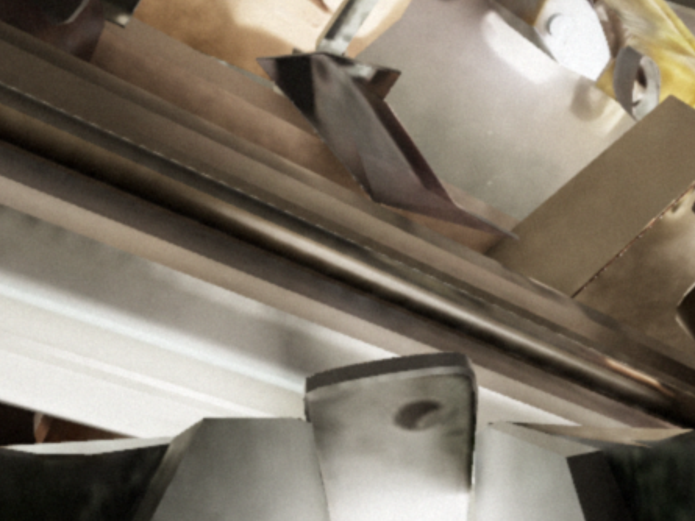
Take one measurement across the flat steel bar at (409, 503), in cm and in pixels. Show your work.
Real size: about 2.2 cm
Endpoints: (328, 513), (469, 497)
Size in pixels = sqrt((469 - 328)^2 + (513 - 497)^2) = 142 px
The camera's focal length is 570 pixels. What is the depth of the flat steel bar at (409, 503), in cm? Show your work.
Distance from the camera = focal length * real size / size in pixels = 570 * 2.2 / 142 = 8.8 cm
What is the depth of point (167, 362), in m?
0.135
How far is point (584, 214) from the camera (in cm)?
34.0
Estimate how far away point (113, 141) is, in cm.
16.1
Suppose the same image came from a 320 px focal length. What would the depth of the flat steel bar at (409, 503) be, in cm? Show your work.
Distance from the camera = focal length * real size / size in pixels = 320 * 2.2 / 142 = 5.0 cm
